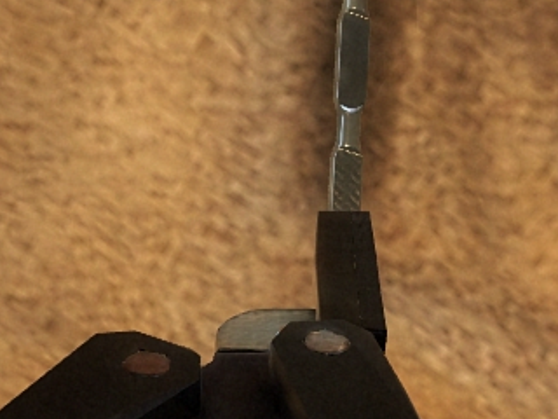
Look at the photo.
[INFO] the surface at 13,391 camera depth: 266 mm
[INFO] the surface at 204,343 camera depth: 257 mm
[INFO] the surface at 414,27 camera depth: 247 mm
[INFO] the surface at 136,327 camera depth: 257 mm
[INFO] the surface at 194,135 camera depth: 247 mm
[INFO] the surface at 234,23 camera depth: 244 mm
